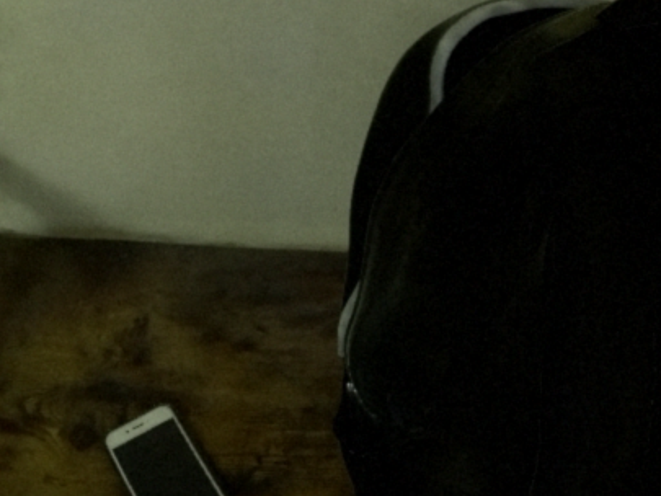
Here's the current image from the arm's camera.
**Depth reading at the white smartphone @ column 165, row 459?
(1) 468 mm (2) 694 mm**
(1)

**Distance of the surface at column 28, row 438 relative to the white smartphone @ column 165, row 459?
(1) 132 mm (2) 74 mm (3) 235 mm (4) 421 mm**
(1)

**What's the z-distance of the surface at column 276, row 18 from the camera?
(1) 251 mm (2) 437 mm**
(2)

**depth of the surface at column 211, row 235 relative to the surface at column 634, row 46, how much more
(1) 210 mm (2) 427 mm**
(2)

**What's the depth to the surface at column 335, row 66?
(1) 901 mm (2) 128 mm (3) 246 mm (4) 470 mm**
(4)

